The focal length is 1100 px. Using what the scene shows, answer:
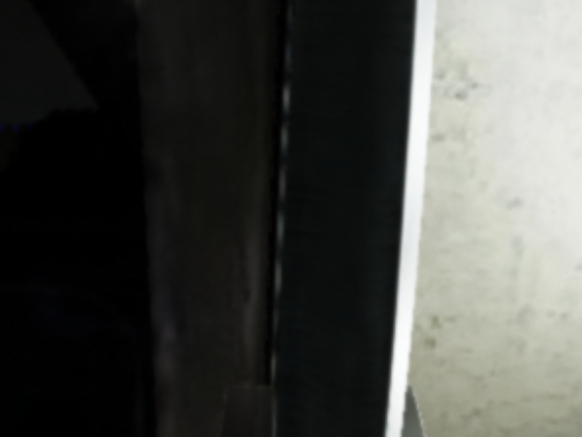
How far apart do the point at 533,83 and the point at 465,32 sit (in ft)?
0.168

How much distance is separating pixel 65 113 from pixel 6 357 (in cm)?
5.0

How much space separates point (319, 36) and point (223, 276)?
6.8 centimetres

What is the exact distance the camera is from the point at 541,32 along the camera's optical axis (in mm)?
575

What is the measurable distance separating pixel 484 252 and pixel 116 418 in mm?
500

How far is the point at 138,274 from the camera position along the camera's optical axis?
17.2 cm

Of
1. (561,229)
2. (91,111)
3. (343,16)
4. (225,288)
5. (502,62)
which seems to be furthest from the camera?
(561,229)

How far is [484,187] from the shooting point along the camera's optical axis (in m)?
0.639

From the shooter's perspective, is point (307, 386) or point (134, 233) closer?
point (307, 386)

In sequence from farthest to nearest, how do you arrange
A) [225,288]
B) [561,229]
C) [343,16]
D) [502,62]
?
[561,229]
[502,62]
[225,288]
[343,16]

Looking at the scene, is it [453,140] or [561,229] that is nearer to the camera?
[453,140]

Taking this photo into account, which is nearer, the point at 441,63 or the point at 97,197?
the point at 97,197

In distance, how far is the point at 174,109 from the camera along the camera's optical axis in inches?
6.08

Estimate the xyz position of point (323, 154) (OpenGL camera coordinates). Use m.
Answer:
(0.004, 0.007, -0.120)

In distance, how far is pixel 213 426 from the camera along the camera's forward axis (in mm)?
198

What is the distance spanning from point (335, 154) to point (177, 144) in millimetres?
45

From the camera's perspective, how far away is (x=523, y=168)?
0.630 m

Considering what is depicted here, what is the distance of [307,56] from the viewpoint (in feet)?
0.390

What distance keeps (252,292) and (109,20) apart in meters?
0.056

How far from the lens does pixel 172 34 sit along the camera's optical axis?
0.147m

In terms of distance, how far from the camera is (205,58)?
15.2 centimetres

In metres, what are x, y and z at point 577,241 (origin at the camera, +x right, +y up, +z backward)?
(0.173, -0.014, -0.664)

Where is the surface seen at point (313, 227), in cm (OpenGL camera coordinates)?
(0.3, -0.1, -12.2)
